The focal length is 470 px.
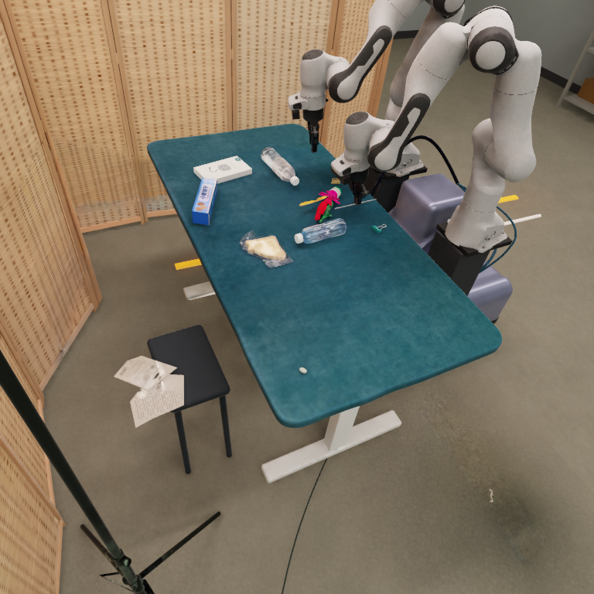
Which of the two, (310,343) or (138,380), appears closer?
(310,343)

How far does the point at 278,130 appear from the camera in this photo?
2114 mm

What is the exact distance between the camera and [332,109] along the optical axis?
259.9 centimetres

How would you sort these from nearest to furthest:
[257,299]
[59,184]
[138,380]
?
[257,299]
[138,380]
[59,184]

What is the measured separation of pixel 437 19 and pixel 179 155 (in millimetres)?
1047

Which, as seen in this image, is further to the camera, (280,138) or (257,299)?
(280,138)

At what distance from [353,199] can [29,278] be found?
121.6cm

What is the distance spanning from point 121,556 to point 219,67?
6.853 feet

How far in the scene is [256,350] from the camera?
1242 mm

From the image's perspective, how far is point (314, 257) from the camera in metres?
1.52

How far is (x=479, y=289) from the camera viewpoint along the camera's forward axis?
199.0 centimetres

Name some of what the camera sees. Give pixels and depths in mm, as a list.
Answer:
- clear water bottle (277, 164): 1807 mm
- black tripod (85, 502): 790 mm
- dark stool (198, 363): 1535 mm
- blue cracker box (209, 196): 1624 mm
- papers (150, 372): 1489 mm

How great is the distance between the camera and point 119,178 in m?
2.47

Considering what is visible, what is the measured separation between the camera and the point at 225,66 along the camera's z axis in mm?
2278

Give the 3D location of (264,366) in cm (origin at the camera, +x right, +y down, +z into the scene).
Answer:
(-8.2, 17.9, 120.8)

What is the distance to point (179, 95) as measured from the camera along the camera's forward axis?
7.572 ft

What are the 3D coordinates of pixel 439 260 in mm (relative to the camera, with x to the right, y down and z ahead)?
(518, -133, 1712)

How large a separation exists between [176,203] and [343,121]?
1.49 meters
